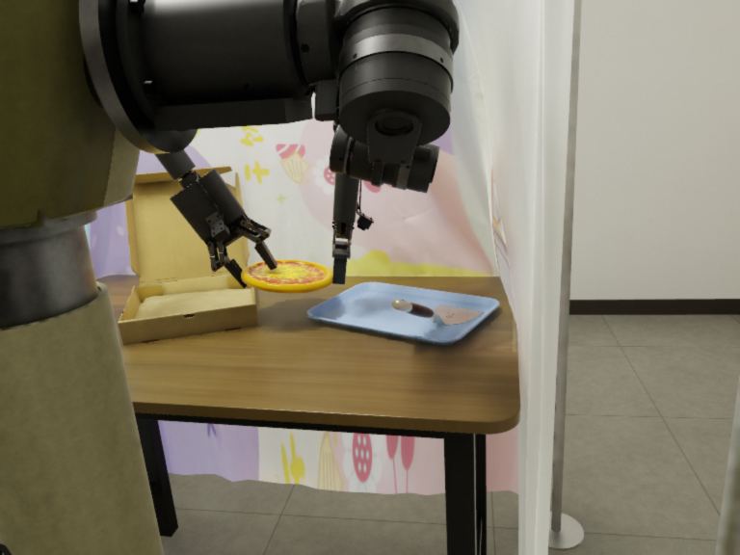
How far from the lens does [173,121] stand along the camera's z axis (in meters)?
0.468

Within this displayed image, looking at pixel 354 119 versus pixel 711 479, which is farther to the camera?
pixel 711 479

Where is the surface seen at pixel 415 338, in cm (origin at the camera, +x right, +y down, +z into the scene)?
(7.6, 10.1, 96.9)

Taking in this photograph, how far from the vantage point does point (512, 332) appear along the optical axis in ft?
3.220

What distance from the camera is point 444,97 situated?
419 millimetres

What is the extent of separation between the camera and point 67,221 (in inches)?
21.19

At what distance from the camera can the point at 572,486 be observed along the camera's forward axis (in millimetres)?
1724

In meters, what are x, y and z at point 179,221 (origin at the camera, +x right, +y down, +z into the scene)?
(-0.424, -0.126, 1.303)

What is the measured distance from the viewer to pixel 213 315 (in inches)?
41.68

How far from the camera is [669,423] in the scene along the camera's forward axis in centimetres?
200.4

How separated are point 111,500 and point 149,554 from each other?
0.104 m

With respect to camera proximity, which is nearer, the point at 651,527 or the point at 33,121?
the point at 33,121

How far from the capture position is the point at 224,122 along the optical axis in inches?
18.17

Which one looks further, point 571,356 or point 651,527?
point 571,356

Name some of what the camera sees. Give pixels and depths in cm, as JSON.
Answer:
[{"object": "blue tray", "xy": [361, 300], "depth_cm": 118.1}, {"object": "silver spatula", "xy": [464, 316], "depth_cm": 105.2}]

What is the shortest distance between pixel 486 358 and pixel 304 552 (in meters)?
0.947

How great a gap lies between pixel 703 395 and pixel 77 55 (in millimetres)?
2332

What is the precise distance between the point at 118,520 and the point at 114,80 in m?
0.454
